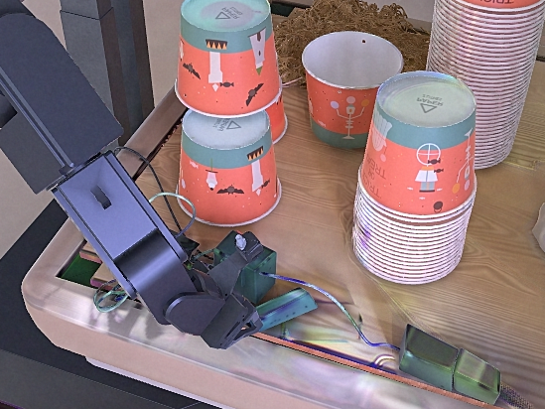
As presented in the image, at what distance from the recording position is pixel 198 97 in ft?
4.326

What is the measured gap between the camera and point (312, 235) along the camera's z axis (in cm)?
133.5

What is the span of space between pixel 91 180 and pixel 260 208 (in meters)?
0.431

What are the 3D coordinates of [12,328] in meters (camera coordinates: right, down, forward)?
(-0.536, 0.255, 1.866)

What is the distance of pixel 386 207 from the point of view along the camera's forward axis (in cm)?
118.7

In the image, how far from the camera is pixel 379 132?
114.8cm

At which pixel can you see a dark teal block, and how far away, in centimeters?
(287, 303), 120.2 centimeters

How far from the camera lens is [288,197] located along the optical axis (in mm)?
1398

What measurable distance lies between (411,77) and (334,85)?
0.211 meters

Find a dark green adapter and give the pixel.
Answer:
(417,361)

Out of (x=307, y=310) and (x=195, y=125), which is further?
(x=195, y=125)

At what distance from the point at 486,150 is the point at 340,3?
47.0 centimetres

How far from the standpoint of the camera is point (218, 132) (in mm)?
1311

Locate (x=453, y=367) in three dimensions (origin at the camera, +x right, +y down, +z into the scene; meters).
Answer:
(0.226, 0.204, 1.104)

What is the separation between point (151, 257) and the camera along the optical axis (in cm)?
97.9

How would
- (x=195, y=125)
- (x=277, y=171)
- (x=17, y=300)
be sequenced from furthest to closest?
1. (x=17, y=300)
2. (x=277, y=171)
3. (x=195, y=125)

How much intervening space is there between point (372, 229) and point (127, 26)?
2.081ft

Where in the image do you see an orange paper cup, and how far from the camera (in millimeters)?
(235, 50), 1260 millimeters

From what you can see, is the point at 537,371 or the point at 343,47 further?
the point at 343,47

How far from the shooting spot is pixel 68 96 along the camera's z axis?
3.058 feet
